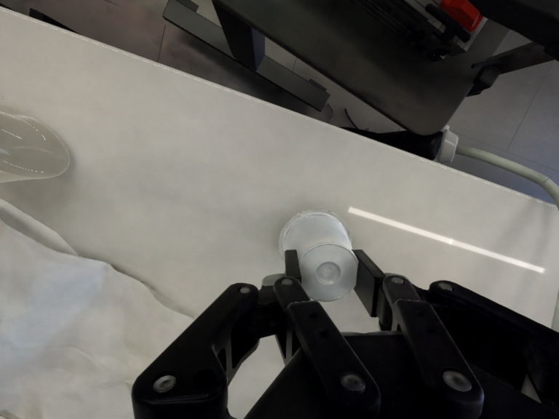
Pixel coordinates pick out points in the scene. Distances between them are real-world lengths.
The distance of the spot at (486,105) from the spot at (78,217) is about 133.2 centimetres.
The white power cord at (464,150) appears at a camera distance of 23.6 centimetres.
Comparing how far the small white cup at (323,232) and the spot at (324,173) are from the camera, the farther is the spot at (324,173).
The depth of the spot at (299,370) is 7.6 centimetres.
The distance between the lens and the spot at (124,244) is 21.6 centimetres.
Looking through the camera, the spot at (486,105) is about 104.7 centimetres away.
